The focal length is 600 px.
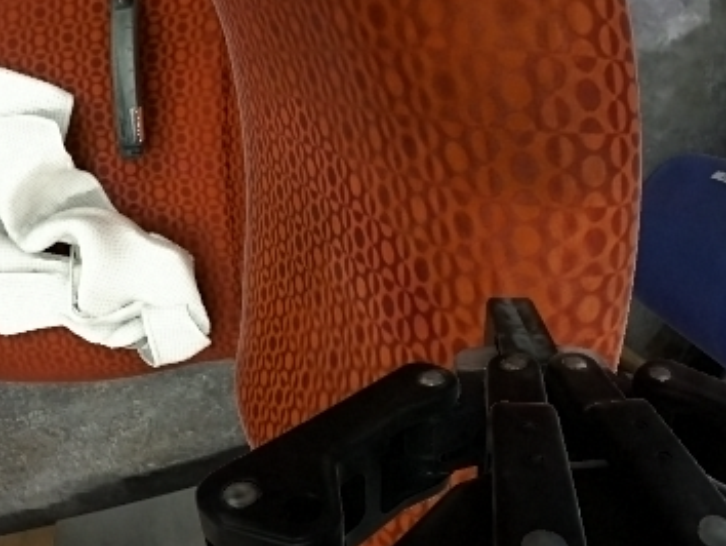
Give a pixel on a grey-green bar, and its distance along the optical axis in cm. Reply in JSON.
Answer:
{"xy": [134, 148], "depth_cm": 57.7}

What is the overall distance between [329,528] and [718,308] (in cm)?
126.7

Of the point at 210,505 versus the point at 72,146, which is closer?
the point at 210,505

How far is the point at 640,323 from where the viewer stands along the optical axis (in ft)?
5.201

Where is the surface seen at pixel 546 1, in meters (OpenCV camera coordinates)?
(0.068, -0.100, 0.201)

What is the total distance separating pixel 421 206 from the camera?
27.4 cm

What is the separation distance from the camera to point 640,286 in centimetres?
140.1

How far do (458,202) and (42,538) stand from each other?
132.1 centimetres

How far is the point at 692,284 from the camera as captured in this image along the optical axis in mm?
1186

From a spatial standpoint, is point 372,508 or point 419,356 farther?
point 419,356

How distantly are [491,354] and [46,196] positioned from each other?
586 mm

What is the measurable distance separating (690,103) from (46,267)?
149.0 cm

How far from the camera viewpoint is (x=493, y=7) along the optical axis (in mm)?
204

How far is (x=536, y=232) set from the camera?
9.18 inches

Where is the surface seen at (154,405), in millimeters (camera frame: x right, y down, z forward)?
(-456, 291, 1252)

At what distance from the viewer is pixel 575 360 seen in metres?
0.123

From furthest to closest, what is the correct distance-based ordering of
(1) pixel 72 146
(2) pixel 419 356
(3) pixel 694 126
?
1. (3) pixel 694 126
2. (1) pixel 72 146
3. (2) pixel 419 356

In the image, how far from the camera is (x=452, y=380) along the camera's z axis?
11.8cm
